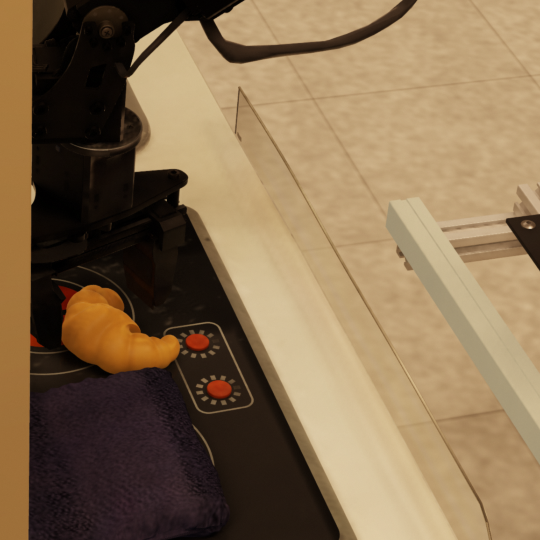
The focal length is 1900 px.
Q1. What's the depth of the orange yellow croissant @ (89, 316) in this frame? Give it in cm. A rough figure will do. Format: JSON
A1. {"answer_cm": 91}

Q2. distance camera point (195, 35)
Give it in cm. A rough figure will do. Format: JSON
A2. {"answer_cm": 253}

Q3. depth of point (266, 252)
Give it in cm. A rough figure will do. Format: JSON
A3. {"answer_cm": 101}

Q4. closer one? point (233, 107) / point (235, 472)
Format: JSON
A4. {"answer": "point (235, 472)"}

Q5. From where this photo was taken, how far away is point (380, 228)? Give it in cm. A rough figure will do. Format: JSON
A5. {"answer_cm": 221}

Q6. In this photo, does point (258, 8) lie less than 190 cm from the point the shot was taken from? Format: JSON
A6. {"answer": false}

